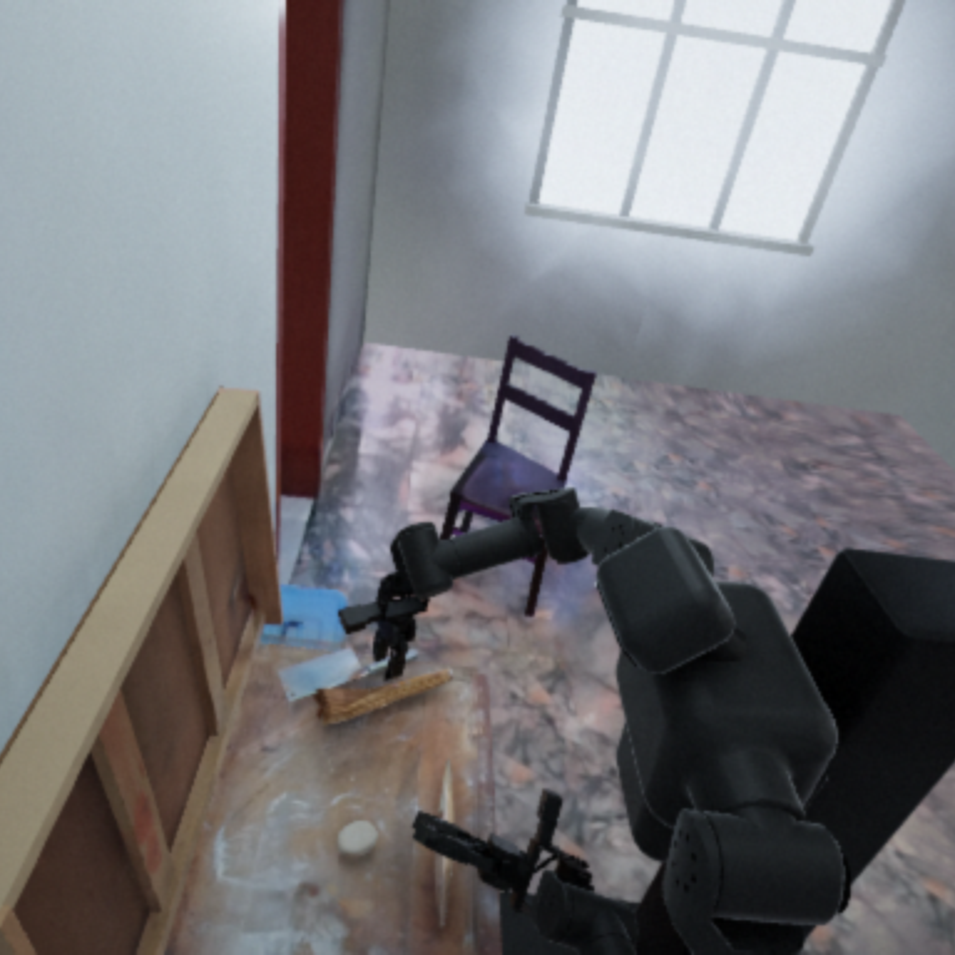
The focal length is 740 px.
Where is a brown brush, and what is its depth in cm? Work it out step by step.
Pixel: (341, 707)
Endpoints: (318, 707), (429, 690)
Span in the image = √((429 − 318)² + (707 − 690)²) = 112 px
Physical span ≈ 23.9 cm
Distance = focal length × physical span / span in the image = 740 × 23.9 / 112 = 157.9 cm
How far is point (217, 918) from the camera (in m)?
1.179
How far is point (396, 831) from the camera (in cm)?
134.3
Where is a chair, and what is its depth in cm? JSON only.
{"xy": [498, 463], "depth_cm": 277.0}
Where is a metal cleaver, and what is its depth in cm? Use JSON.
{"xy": [324, 675], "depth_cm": 160.9}
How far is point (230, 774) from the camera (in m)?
1.387
